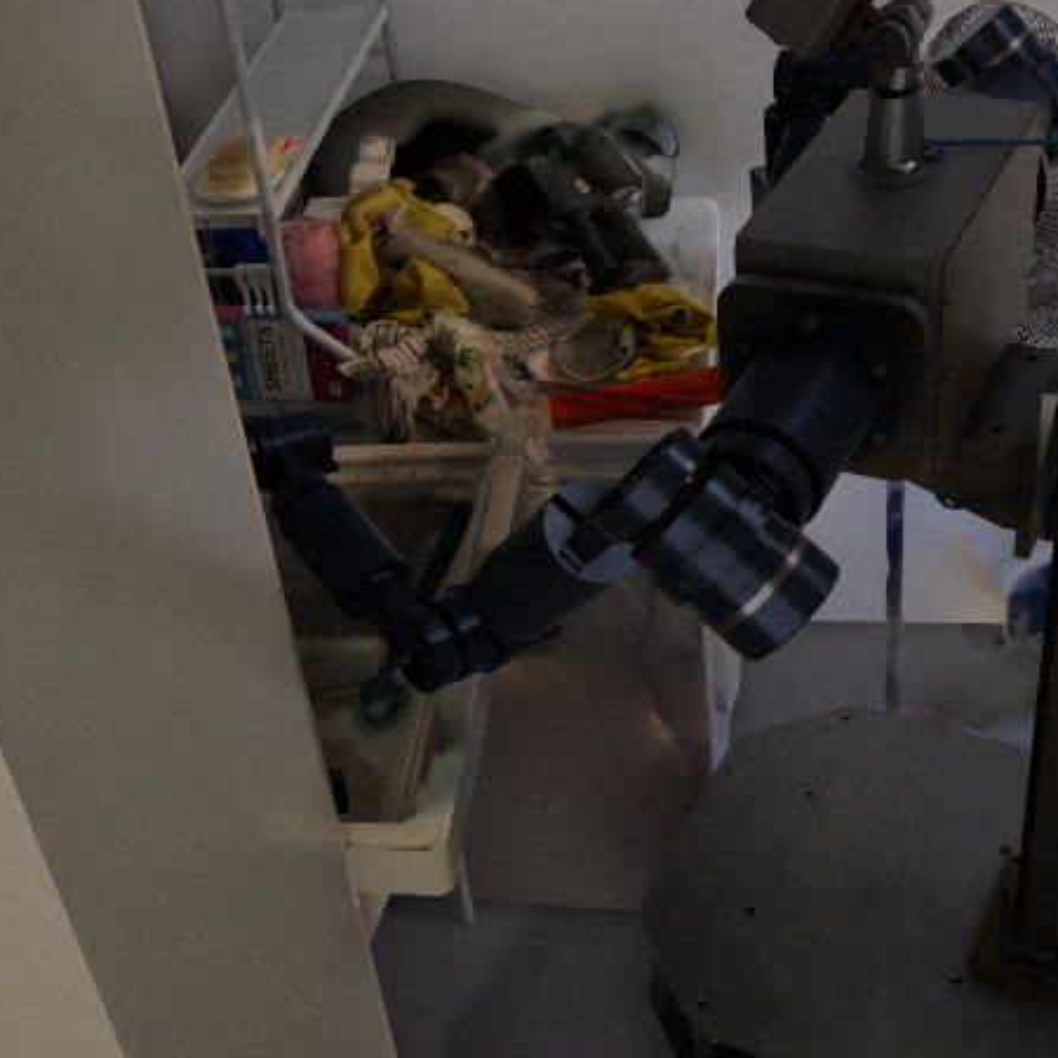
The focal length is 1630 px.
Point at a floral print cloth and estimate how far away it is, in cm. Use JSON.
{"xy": [466, 391], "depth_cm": 184.7}
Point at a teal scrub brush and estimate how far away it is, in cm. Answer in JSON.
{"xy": [372, 694], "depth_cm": 183.8}
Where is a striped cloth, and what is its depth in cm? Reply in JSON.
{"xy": [382, 356], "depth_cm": 180.9}
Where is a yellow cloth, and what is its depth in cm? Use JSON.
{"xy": [349, 233], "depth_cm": 191.0}
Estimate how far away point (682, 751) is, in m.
2.156
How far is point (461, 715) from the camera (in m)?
1.471
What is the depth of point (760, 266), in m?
1.298
